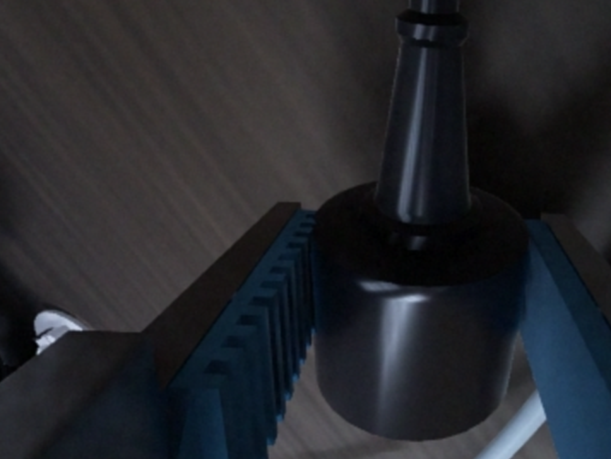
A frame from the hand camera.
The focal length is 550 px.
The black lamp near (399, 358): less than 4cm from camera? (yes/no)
No
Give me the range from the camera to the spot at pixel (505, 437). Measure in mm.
101mm
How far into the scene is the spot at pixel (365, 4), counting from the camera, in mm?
95mm
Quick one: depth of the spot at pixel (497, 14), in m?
0.083m
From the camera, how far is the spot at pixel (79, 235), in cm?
18.0cm
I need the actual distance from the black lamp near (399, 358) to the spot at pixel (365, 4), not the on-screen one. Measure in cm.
5.9cm
